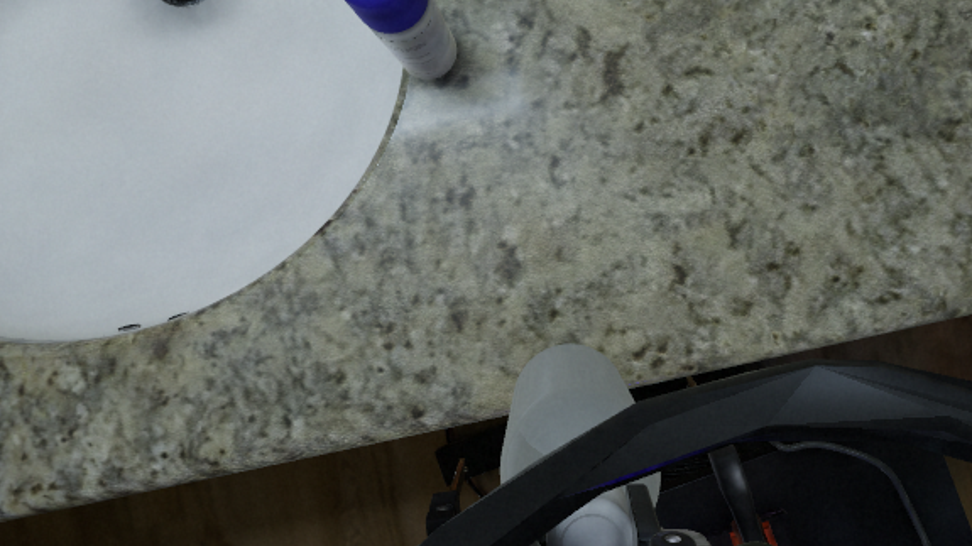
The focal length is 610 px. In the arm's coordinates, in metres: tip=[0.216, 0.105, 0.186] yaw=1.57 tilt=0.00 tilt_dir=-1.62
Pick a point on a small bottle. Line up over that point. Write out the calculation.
Small bottle: pixel (416, 43)
Where the gripper would land: (578, 404)
Gap right in the picture ~ -0.083 m
Gap up in the picture ~ 0.188 m
Picture right, in the arm's axes = (cos(yaw), sin(yaw)) = (cos(1.57), sin(1.57)) = (0.001, 1.000)
Picture up, in the arm's axes = (-sin(yaw), cos(yaw)) = (-1.000, 0.001)
Move = gap right * picture right + gap up * picture up = -0.083 * (0.001, 1.000) + 0.188 * (-1.000, 0.001) = (-0.188, -0.083) m
Target = tip + move = (0.216, 0.105) + (-0.188, -0.083) = (0.028, 0.022) m
Distance to move = sqrt((-0.188)**2 + (-0.083)**2) = 0.206 m
Lined up before moving (within 0.02 m)? 0.206 >= 0.02, so no
